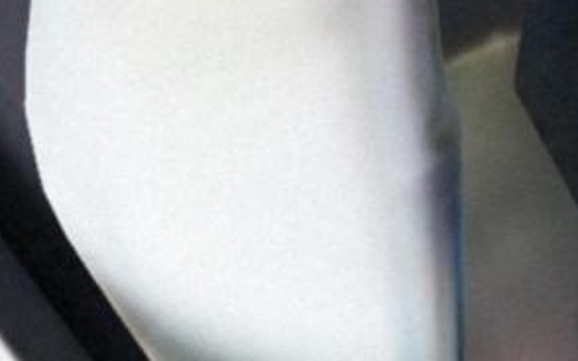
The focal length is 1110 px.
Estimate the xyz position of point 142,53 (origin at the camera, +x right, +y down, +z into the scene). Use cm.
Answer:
(-0.8, -0.7, 5.6)

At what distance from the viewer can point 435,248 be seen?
62 millimetres

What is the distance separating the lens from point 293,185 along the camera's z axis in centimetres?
5.8

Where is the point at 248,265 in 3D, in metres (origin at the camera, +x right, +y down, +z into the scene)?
(-0.002, 0.005, 0.059)

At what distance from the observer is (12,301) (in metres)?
0.225

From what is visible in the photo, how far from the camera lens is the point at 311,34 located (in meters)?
0.057

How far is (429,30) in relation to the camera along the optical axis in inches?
2.44

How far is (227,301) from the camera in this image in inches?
2.34

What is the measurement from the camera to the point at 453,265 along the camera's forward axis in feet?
0.211

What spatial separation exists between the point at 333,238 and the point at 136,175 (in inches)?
0.43

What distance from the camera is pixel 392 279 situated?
0.199ft

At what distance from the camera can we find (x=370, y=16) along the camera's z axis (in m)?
0.058

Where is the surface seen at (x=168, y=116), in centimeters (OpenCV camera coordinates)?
(-0.6, -0.3, 5.7)
